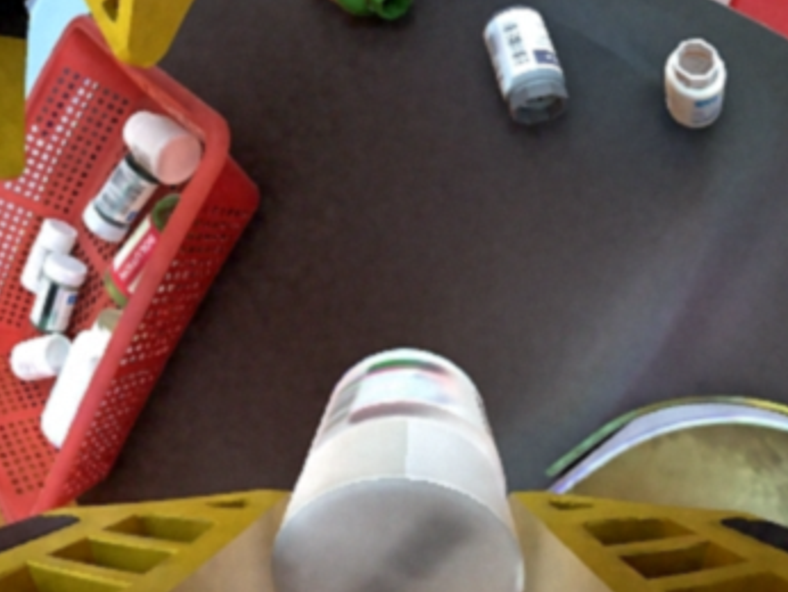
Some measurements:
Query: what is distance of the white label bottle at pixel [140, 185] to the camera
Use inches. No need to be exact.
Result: About 14 in.
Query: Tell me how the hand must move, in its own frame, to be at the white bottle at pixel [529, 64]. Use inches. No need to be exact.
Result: In gripper coordinates, the offset from the fingertips to the white bottle at pixel [529, 64] is 2 in to the right, 4 in up and 7 in forward.
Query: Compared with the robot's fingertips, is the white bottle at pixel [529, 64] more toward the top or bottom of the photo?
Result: The white bottle at pixel [529, 64] is nearer the top of the photo than the robot's fingertips.
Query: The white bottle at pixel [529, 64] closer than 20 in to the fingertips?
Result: yes
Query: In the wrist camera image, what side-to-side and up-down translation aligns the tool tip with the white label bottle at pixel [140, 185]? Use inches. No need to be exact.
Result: Go 7 in to the left and 1 in up.
